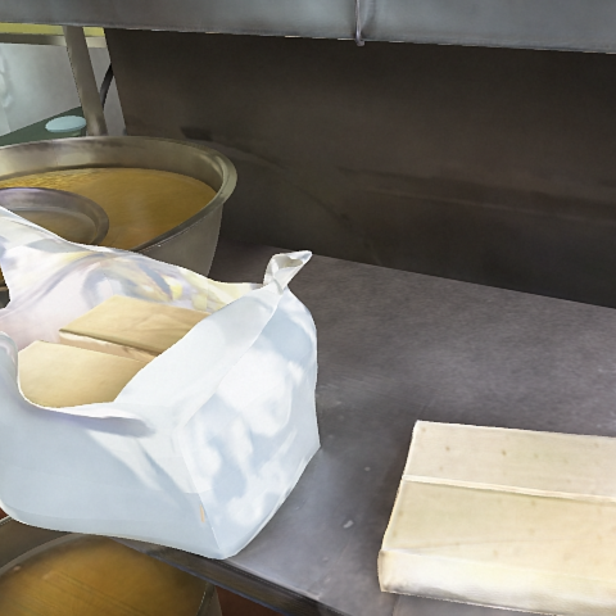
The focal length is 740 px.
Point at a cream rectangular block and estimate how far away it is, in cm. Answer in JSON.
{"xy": [538, 564], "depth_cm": 53.0}
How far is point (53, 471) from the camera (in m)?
0.604
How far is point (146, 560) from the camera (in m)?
1.166
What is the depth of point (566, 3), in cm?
28.3
